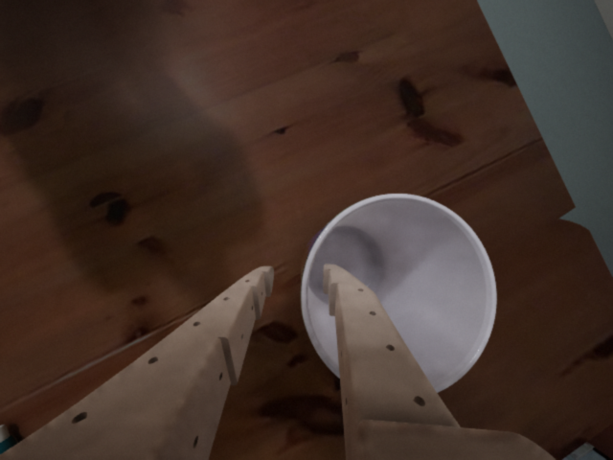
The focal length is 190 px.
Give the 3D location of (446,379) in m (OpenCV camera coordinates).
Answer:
(0.056, 0.060, 0.077)

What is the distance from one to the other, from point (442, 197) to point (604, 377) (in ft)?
0.809

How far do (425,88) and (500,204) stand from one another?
13.8 centimetres

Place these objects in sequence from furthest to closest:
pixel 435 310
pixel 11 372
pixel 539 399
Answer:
pixel 539 399, pixel 11 372, pixel 435 310

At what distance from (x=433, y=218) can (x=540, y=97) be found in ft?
5.619

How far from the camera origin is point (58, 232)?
0.523ft

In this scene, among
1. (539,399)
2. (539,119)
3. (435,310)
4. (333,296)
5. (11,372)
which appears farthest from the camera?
(539,119)

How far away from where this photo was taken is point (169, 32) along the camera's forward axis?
174 mm

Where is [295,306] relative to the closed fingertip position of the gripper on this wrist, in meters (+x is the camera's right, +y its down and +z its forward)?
(-0.012, 0.051, 0.089)

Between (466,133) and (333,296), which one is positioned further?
(466,133)

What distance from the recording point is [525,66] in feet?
3.448

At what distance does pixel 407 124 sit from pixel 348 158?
70 millimetres

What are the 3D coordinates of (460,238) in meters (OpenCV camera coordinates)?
(0.069, 0.004, 0.086)

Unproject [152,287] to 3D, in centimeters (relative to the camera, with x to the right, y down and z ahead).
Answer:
(-13.1, 4.9, 16.3)

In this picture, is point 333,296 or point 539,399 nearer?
point 333,296

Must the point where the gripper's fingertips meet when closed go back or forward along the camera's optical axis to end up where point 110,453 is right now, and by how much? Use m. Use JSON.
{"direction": "back", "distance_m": 0.059}

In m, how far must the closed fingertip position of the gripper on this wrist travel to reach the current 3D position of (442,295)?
0.076

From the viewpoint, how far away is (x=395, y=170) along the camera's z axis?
18.6 centimetres

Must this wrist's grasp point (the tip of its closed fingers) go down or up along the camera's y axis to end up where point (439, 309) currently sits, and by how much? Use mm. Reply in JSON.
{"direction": "down", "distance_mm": 25}

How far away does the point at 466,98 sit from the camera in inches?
7.69

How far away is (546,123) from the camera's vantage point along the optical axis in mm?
1046

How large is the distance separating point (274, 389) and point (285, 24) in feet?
1.101

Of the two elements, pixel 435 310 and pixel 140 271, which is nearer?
pixel 435 310

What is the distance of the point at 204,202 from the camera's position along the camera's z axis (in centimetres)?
17.0

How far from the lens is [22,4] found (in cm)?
16.5

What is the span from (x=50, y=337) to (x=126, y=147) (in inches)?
6.60

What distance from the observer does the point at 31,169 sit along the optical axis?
6.29 inches
